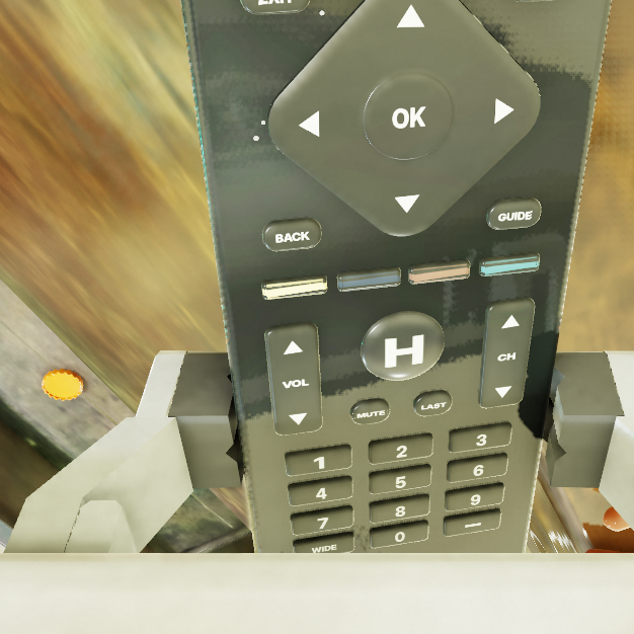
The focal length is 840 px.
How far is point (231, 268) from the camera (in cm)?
11.5
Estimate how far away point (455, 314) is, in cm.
12.8
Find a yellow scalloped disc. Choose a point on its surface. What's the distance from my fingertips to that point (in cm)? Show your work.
Where the fingertips would meet: pixel (395, 372), depth ≈ 15.1 cm
Yellow scalloped disc: pixel (53, 380), depth ≈ 69.8 cm
Ahead = object depth - fingertip depth = 69.8 - 15.1 = 54.7 cm
Right of the fingertips ≈ -28.5 cm
Down from the fingertips ≈ 4.7 cm
Straight-line distance = √(ahead² + right² + down²) = √(54.7² + (-28.5)² + 4.7²) = 61.9 cm
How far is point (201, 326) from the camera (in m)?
0.34
